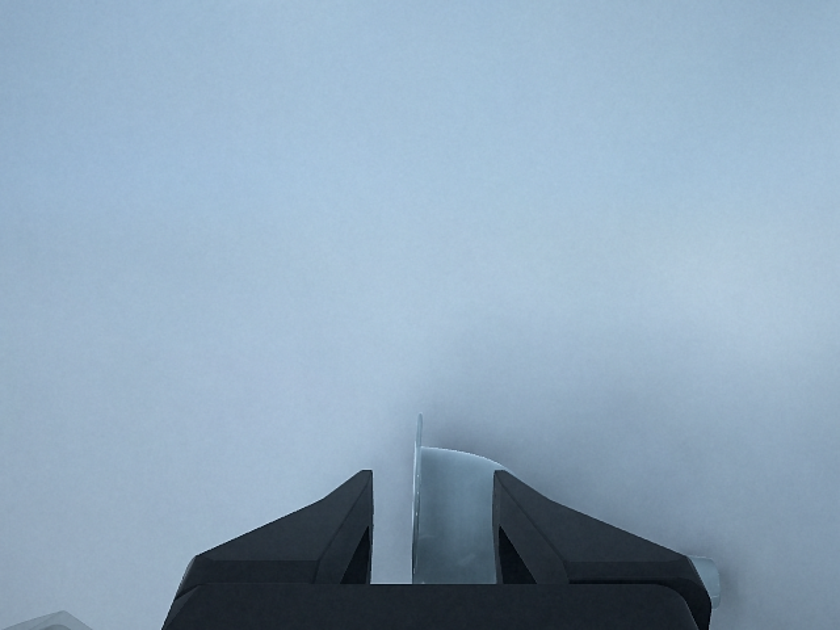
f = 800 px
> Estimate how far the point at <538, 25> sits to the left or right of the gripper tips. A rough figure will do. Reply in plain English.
About 3 centimeters to the right.
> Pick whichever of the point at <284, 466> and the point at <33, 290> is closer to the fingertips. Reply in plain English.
Pretty sure it's the point at <284, 466>.
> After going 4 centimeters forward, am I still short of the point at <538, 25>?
Yes.
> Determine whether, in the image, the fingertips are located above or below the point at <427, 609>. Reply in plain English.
In the image, the fingertips are above the point at <427, 609>.
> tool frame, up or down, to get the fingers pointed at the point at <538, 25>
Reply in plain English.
Shift up.
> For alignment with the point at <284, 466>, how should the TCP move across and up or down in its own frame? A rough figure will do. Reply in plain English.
Go 5 centimeters to the left and 5 centimeters down.
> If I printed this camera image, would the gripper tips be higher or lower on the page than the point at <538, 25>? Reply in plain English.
The gripper tips are lower in the camera image.
